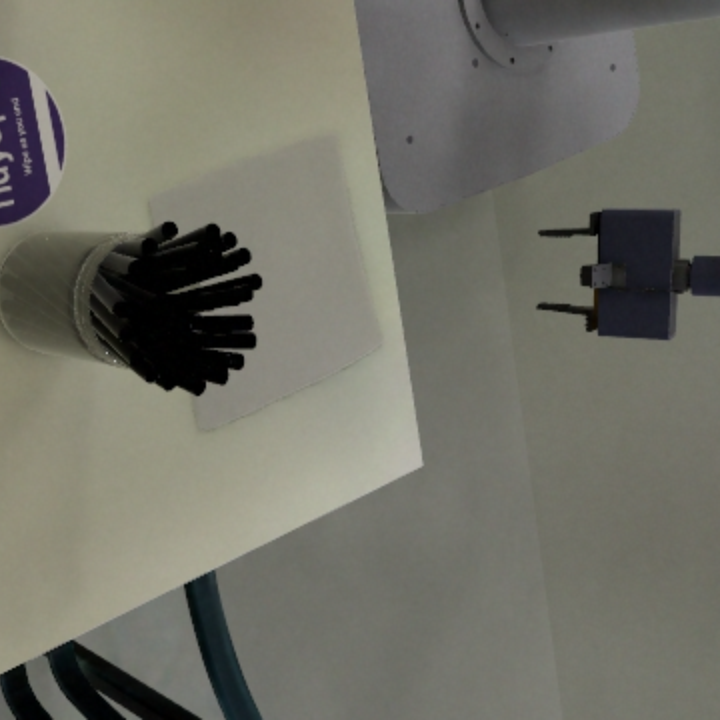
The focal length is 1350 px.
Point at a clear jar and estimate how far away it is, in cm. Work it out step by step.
Location: (43, 307)
Endpoints: (59, 355), (72, 230)
Span in the image = √((72 − 59)² + (355 − 230)²) = 126 px
Physical span ≈ 9.0 cm
Depth = focal length × physical span ÷ span in the image = 1350 × 9.0 ÷ 126 = 96.4 cm
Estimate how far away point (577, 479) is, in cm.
266.6
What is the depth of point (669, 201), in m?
2.770
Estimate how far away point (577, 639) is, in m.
2.716
